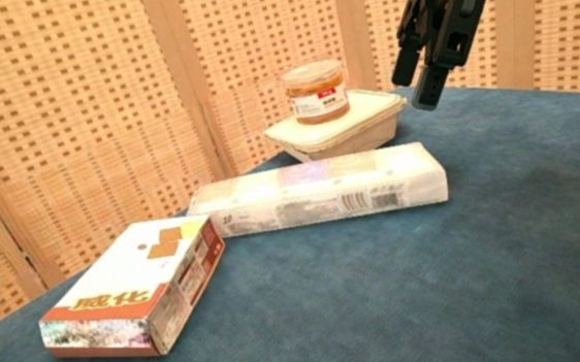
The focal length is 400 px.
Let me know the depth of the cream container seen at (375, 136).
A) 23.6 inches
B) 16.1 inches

A) 23.6 inches

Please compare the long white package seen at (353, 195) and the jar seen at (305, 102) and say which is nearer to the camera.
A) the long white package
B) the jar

A) the long white package

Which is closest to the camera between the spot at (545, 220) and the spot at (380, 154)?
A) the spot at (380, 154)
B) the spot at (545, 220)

B) the spot at (545, 220)

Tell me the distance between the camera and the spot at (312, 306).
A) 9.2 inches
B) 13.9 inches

B) 13.9 inches

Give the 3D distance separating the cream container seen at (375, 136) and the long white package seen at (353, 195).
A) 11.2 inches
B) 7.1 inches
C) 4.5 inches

B) 7.1 inches

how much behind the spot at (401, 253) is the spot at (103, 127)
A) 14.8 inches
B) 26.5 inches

A) 14.8 inches

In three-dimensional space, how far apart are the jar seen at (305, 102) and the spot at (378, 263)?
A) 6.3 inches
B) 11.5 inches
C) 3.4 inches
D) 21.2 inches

B) 11.5 inches

